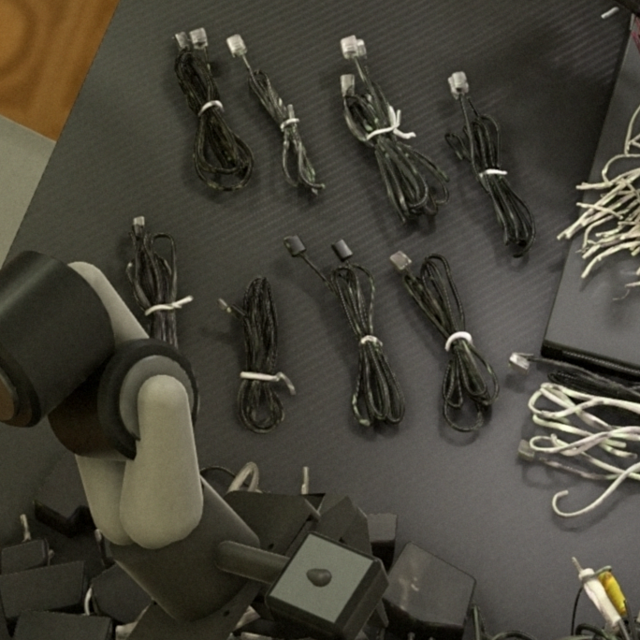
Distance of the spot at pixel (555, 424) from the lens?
1.4 m
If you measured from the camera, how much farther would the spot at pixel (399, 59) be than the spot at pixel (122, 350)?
0.5 m
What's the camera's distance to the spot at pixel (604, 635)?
1.3 m
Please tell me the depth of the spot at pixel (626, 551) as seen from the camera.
1.4 m
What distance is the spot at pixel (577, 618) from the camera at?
1.4 m
